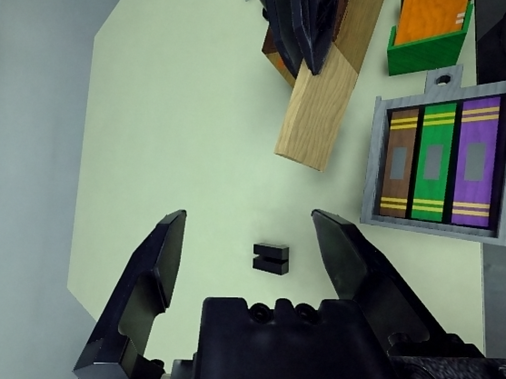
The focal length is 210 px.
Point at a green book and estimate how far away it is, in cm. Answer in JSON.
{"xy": [430, 185], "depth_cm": 14.9}
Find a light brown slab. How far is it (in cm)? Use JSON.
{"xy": [309, 139], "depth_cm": 14.9}
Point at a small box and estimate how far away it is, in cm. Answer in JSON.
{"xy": [451, 43], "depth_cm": 17.1}
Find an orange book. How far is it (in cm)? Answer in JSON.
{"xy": [418, 17], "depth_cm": 18.1}
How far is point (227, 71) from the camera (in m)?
0.391
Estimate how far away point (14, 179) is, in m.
1.115
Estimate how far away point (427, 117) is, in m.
0.153
